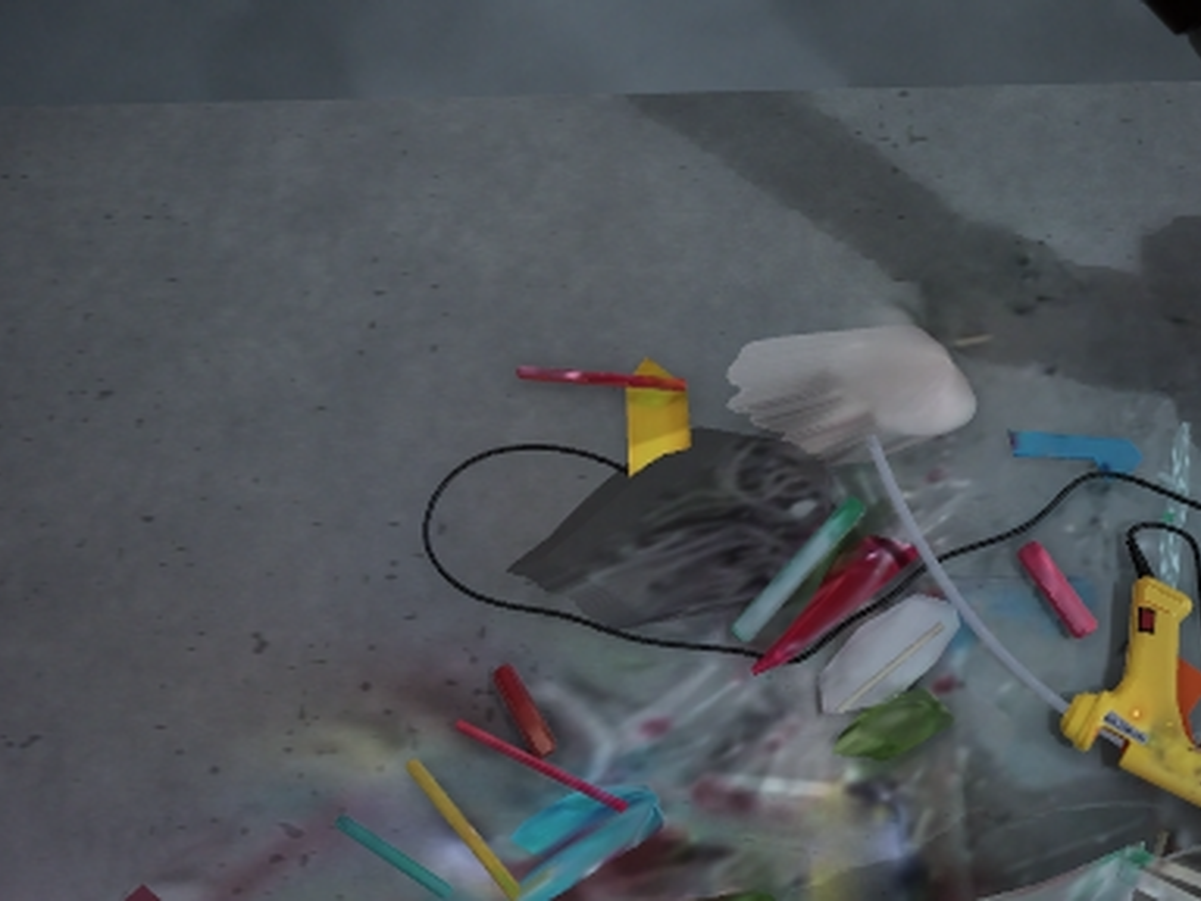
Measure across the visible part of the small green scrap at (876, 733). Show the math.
Actual span ≈ 6.7 cm
Edge pixels: (838, 753), (941, 702)
Span in pixels = √((941 − 838)² + (753 − 702)²) = 115 px
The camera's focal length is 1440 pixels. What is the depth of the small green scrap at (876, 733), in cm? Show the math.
Depth = focal length × actual span / span in pixels = 1440 × 6.7 / 115 = 83.9 cm
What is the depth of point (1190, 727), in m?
0.81
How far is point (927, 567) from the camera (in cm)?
87.0
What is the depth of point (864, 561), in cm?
87.2
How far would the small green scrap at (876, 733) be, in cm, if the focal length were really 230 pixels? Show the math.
Depth = focal length × actual span / span in pixels = 230 × 6.7 / 115 = 13.4 cm
